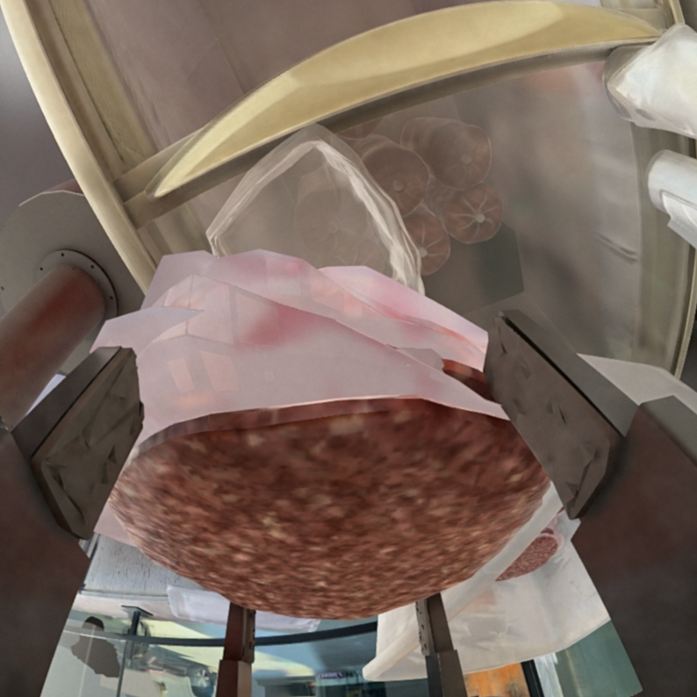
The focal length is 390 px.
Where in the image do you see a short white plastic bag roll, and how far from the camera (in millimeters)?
[647,81], 157 millimeters

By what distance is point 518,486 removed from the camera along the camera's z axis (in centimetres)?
7.6

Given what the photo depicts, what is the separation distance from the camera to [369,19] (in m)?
0.653

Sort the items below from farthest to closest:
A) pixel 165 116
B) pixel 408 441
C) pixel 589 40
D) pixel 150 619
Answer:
1. pixel 150 619
2. pixel 165 116
3. pixel 589 40
4. pixel 408 441

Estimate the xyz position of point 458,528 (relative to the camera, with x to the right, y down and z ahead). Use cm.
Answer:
(2.7, 4.4, 8.5)

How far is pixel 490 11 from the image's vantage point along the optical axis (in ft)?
0.567

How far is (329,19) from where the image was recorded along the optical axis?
64.8 centimetres

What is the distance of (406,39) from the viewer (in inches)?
7.20

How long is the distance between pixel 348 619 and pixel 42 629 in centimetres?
12.6

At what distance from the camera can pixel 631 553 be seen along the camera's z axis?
0.109ft

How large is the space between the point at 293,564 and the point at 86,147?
0.953ft

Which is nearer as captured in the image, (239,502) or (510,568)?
(239,502)

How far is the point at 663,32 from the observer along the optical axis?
6.77 inches

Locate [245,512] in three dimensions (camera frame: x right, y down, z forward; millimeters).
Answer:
(-20, 33, 72)

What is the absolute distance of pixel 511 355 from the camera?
6.4 cm

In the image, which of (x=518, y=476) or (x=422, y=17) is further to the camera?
(x=422, y=17)

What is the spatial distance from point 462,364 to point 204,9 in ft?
3.264

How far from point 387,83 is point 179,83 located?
1.119 ft
